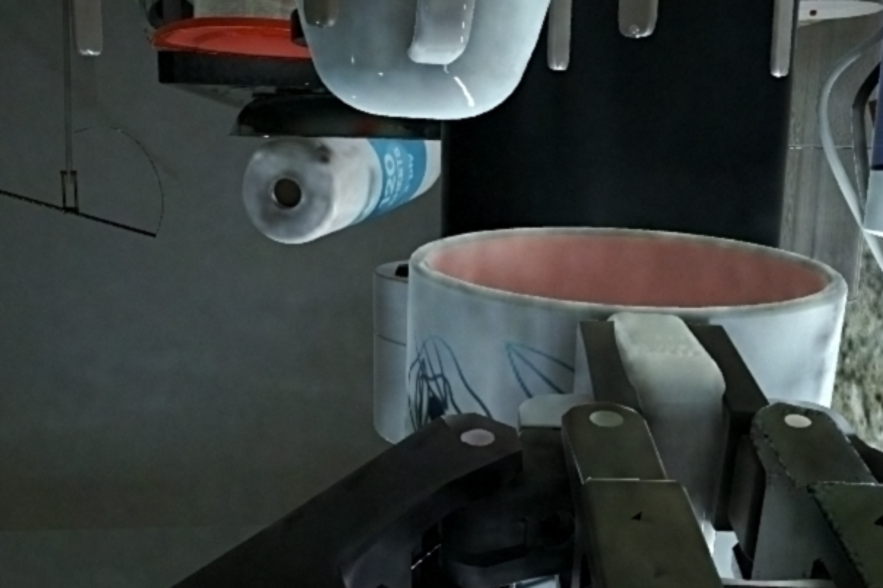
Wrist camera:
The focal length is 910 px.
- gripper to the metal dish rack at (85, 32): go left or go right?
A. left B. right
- A
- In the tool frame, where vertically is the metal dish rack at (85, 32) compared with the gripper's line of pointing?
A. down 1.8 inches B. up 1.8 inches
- B
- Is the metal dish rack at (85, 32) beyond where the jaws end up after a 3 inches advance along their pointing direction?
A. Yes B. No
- A
